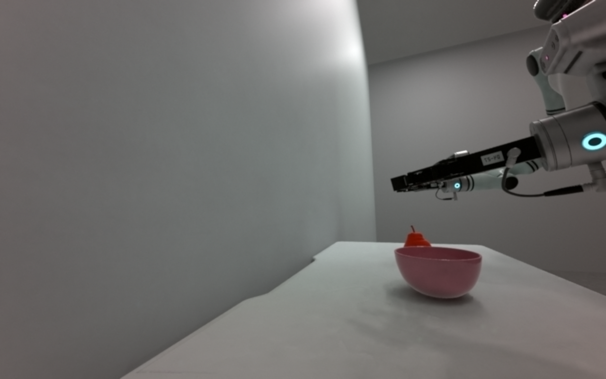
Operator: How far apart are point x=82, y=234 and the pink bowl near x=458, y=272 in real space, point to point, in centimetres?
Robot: about 48.6 cm
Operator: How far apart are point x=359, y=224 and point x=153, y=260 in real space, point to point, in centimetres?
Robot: about 189.2 cm
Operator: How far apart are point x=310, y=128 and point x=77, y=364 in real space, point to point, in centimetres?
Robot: about 79.1 cm
